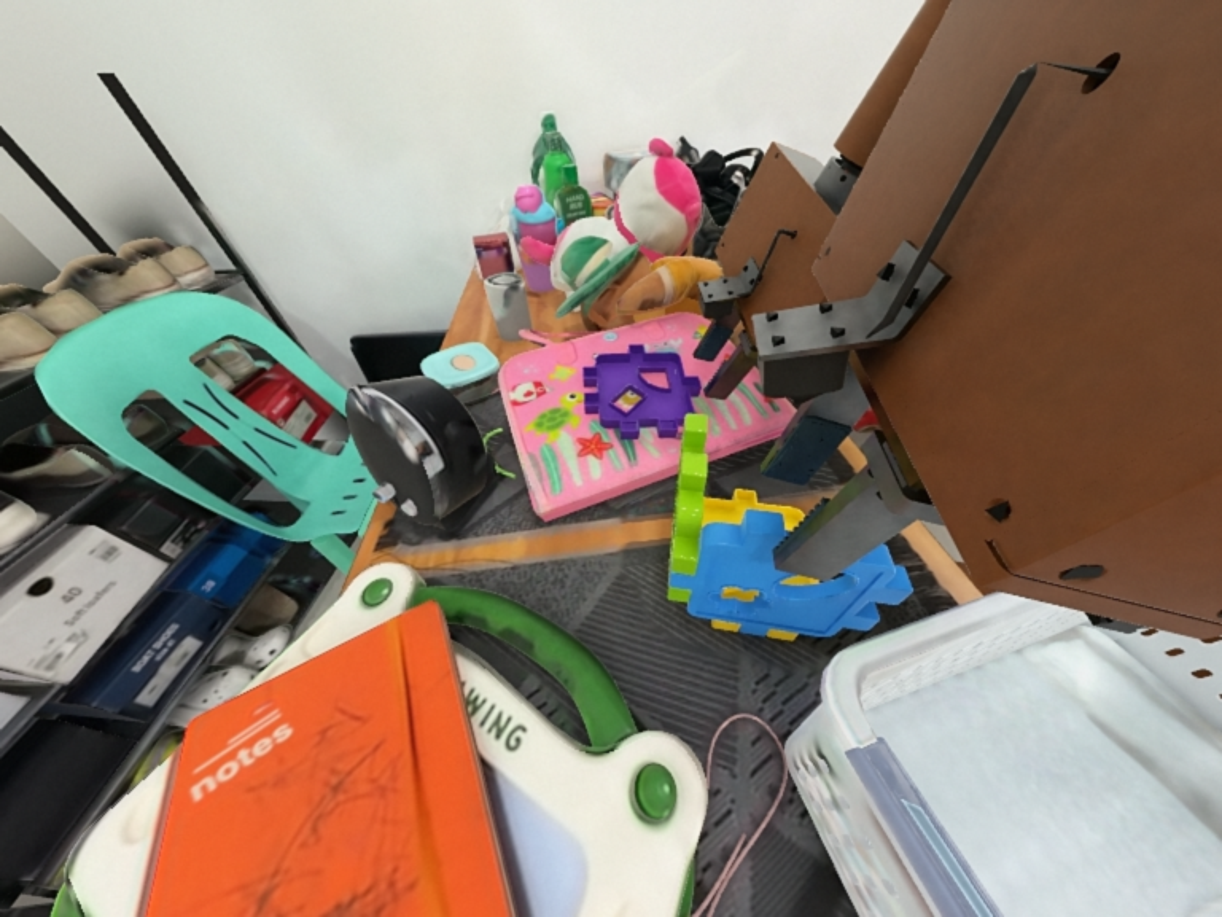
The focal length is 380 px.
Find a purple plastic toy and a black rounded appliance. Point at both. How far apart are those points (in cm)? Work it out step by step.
Purple plastic toy: at (661, 416), depth ≈ 37.9 cm
Black rounded appliance: at (396, 449), depth ≈ 28.8 cm
Offset in the image plane ≈ 21.7 cm
Depth offset = 37.9 − 28.8 = 9.1 cm
Straight-line distance = √(offset in the image plane² + depth offset²) = √(21.7² + 9.1²) = 23.5 cm
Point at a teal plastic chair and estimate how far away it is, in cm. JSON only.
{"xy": [180, 319], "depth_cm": 68.5}
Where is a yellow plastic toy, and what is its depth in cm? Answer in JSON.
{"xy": [742, 567], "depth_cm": 20.9}
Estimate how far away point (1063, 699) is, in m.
0.227
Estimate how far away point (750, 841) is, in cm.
19.2
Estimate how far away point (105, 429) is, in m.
0.557
